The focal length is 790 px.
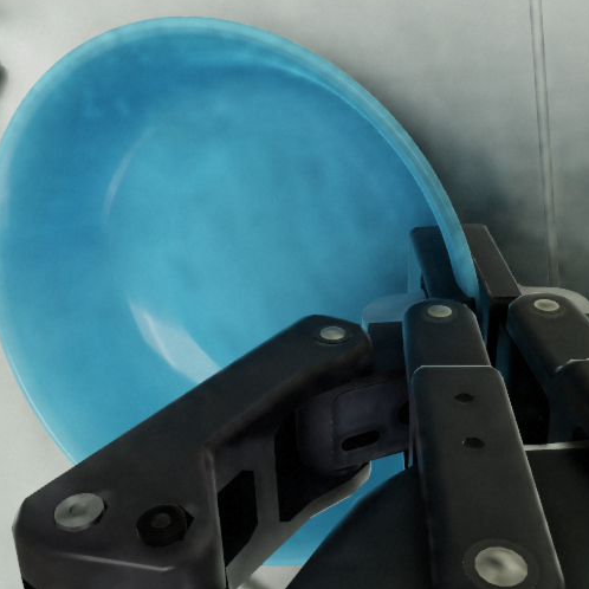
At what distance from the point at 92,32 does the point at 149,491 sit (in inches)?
5.97

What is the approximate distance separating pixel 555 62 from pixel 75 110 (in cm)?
10.2

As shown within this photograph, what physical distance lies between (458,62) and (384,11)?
20mm

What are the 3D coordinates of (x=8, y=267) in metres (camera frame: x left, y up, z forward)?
(0.067, 0.006, 0.188)

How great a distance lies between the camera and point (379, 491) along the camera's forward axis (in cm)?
9.9

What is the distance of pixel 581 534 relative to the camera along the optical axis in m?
0.087

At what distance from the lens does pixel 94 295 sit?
207 mm

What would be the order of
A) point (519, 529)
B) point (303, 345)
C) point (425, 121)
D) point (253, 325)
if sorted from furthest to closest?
point (253, 325) > point (425, 121) > point (303, 345) > point (519, 529)

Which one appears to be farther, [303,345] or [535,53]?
[535,53]

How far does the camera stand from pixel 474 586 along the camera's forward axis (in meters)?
0.072

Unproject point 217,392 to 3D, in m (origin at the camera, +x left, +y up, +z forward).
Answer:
(0.011, -0.013, 0.109)

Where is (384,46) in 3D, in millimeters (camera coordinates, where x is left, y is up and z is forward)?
(-20, 55, 172)

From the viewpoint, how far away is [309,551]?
0.172 meters

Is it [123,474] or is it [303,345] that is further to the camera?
[303,345]

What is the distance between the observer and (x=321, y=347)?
119mm

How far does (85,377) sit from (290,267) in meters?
0.059

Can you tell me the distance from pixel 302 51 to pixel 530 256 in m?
0.075

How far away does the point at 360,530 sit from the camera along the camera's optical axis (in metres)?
0.090

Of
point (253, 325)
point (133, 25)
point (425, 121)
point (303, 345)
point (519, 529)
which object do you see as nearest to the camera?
point (519, 529)

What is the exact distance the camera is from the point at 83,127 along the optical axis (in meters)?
0.179

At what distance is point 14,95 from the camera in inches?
9.02

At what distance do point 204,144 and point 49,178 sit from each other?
0.037 meters

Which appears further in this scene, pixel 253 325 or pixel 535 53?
pixel 253 325
